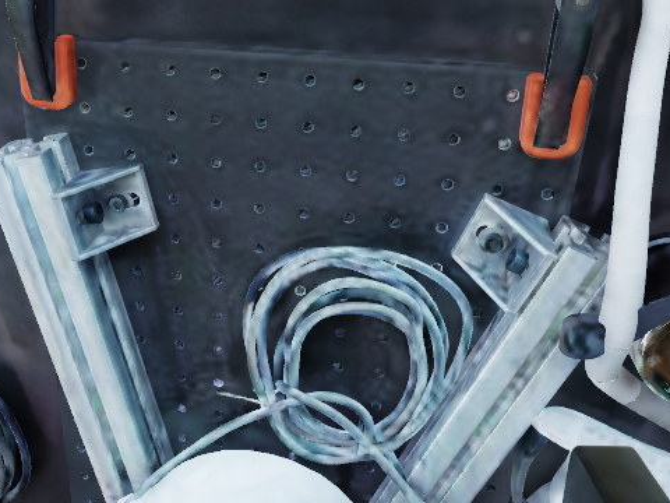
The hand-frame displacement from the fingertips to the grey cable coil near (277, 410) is 2.0 centimeters right, 20.5 centimeters down and 33.6 centimeters forward.
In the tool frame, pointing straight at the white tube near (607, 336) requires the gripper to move down.
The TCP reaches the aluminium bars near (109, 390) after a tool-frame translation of 8.2 centimeters left, 20.2 centimeters down and 35.2 centimeters forward.
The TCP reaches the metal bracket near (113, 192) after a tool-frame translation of 7.5 centimeters left, 8.1 centimeters down and 37.1 centimeters forward.
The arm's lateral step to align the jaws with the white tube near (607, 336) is 17.2 centimeters right.
